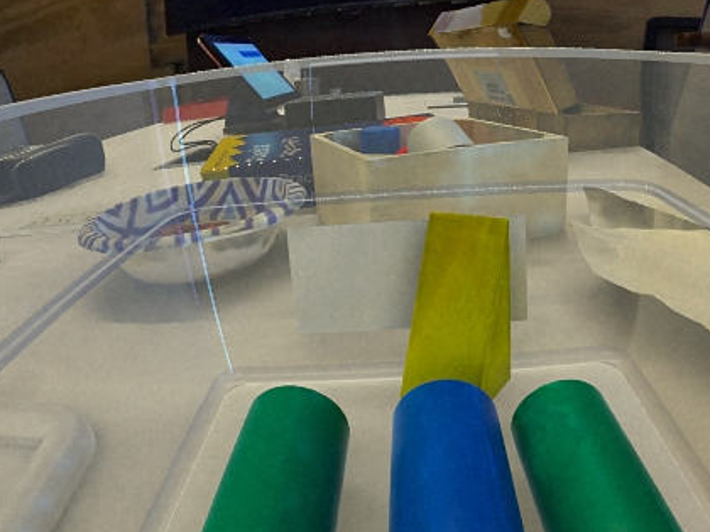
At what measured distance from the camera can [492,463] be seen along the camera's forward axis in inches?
4.22

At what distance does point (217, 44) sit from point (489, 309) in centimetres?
83.7

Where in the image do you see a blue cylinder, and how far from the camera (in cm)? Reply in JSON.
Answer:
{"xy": [443, 428], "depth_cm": 11.6}

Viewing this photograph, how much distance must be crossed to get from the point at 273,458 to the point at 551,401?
0.071 m

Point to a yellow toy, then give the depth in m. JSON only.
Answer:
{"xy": [464, 343], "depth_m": 0.163}

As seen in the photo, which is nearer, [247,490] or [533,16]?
[247,490]

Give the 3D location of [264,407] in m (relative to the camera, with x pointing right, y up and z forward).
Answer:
(-0.024, -0.036, 0.132)

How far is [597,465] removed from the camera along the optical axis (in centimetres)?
10.1

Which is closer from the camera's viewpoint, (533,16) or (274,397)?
(274,397)

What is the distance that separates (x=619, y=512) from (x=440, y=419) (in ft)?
0.153

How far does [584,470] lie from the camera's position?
0.333ft

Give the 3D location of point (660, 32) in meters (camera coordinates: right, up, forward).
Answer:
(0.851, 0.678, 1.234)

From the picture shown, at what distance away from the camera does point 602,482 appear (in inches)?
3.79

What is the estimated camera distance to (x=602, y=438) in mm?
109

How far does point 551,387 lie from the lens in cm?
13.1

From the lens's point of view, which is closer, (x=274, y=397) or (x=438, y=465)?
(x=438, y=465)

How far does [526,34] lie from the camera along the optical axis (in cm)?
50.8

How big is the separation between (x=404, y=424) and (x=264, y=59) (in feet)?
3.383

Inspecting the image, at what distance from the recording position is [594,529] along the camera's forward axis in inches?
3.44
